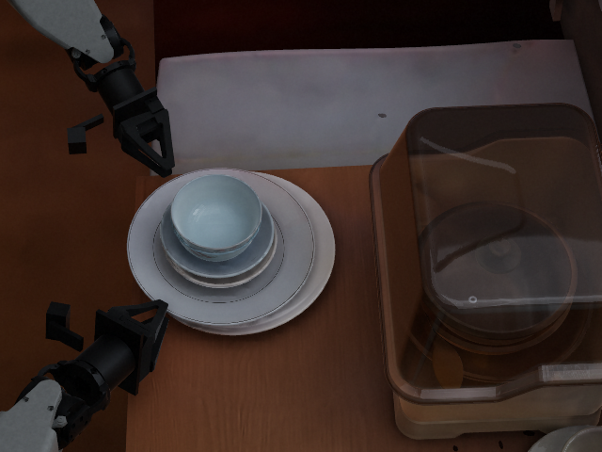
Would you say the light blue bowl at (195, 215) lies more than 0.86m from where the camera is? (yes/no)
Yes.

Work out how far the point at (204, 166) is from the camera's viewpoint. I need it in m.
The depth is 1.65m.

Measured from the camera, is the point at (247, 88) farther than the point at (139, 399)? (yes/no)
Yes.

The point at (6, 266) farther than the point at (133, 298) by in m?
By about 1.01m.

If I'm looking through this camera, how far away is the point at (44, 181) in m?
That's 2.62m.

